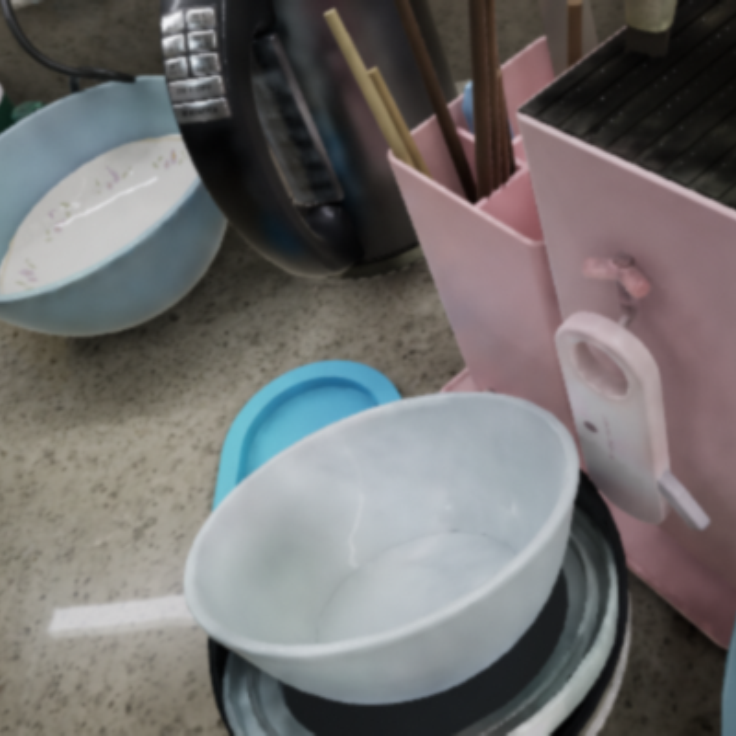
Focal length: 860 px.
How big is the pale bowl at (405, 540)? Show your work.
Real span ≈ 13.6 cm
Edges: (224, 645), (577, 455)
Span in pixels = √((577 - 224)² + (645 - 455)²) = 401 px
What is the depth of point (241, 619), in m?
0.33
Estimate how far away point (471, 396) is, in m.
0.37
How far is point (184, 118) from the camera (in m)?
0.41
